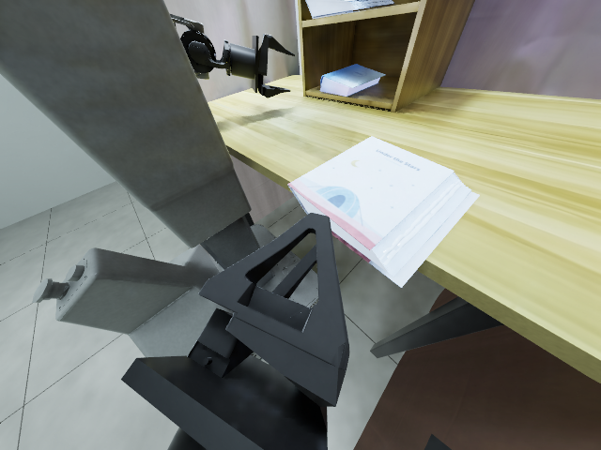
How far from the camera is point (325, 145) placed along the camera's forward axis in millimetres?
358

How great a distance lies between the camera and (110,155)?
209mm

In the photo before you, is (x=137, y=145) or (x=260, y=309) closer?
(x=260, y=309)

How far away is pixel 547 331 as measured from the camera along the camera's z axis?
0.13m

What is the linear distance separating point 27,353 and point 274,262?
1.63 m

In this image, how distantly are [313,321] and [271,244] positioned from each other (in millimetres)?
48

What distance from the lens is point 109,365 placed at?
781 mm

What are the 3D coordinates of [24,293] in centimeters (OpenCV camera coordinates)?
(-169.3, 42.4, 106.8)

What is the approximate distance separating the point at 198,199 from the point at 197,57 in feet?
1.04

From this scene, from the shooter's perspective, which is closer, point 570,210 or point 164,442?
point 570,210

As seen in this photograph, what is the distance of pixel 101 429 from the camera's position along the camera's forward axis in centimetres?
65.0

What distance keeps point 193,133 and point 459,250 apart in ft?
1.20

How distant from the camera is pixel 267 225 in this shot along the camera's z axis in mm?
1231

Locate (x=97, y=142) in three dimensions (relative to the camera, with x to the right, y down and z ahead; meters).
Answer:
(-0.230, -0.093, 0.197)

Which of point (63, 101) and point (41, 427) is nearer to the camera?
point (63, 101)

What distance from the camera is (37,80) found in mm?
155

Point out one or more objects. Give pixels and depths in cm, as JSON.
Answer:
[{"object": "blue album", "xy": [341, 79], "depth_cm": 50.4}, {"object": "white album", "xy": [414, 204], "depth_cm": 20.3}]

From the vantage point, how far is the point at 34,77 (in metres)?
0.15
